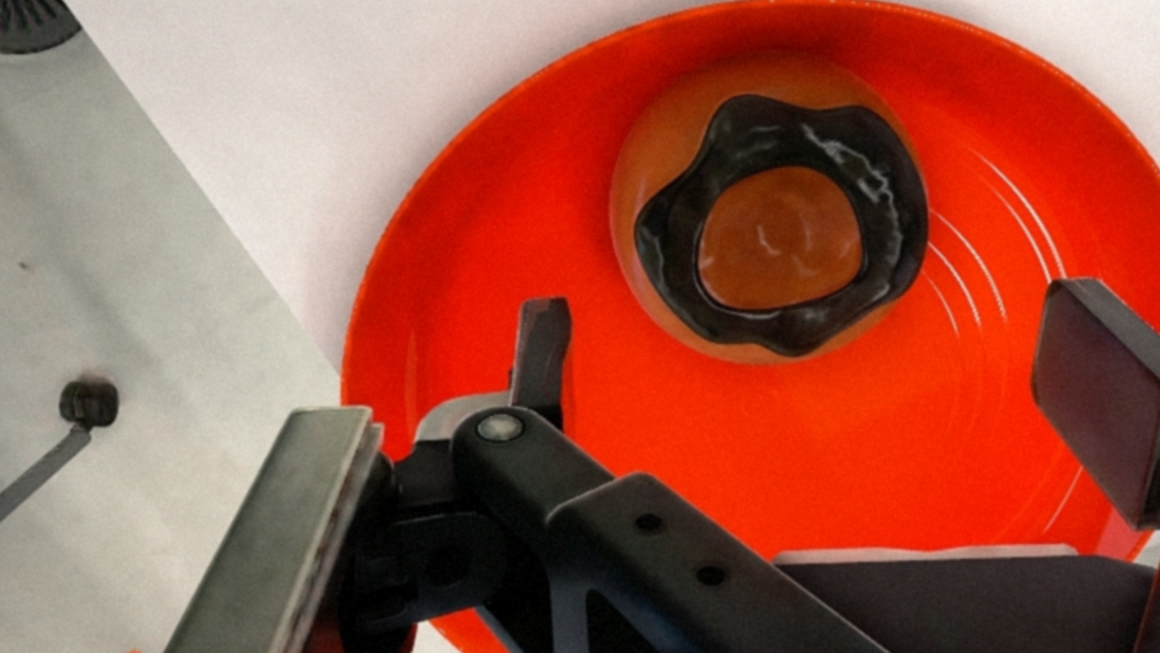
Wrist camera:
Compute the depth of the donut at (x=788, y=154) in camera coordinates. approx. 17.6 centimeters
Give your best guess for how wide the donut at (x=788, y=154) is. approx. 5.7 centimeters
